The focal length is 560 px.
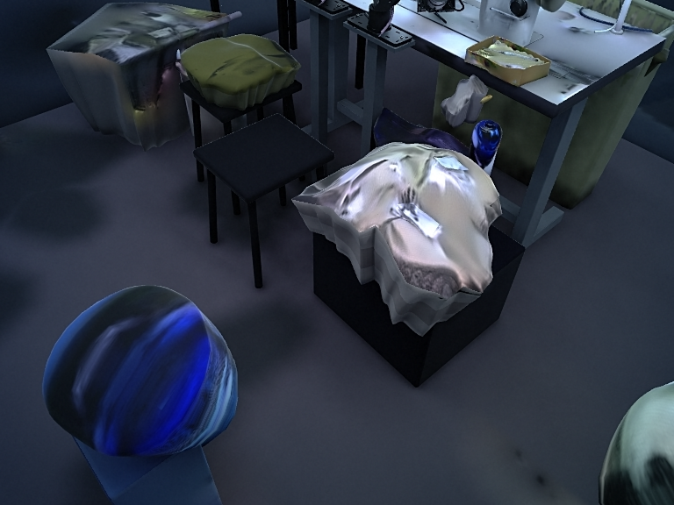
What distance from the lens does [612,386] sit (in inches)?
65.55

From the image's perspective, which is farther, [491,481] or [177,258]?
[177,258]

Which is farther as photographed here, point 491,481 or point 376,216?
point 491,481

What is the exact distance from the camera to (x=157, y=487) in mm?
1053

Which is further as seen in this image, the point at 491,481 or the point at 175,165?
the point at 175,165

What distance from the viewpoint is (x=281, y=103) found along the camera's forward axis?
268.7cm

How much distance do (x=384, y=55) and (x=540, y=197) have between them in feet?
2.270

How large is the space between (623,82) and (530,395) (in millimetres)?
1041

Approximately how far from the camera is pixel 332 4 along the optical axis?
165.7 cm

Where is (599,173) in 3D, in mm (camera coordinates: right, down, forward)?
(1021, -309, 2168)

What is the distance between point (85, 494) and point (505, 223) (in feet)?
5.399

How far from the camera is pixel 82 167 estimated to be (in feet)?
7.611

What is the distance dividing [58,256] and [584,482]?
181.3 centimetres

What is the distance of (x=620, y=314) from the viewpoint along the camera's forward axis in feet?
6.075

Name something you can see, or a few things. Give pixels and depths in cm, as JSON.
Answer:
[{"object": "cardboard box", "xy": [520, 79], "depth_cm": 139.3}, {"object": "black square stool", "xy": [241, 168], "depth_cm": 168.2}]

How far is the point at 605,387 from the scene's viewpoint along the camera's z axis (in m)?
1.662

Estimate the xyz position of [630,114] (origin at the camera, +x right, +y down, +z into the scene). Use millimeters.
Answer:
(1032, -486, 1960)

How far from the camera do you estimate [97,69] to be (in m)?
2.194
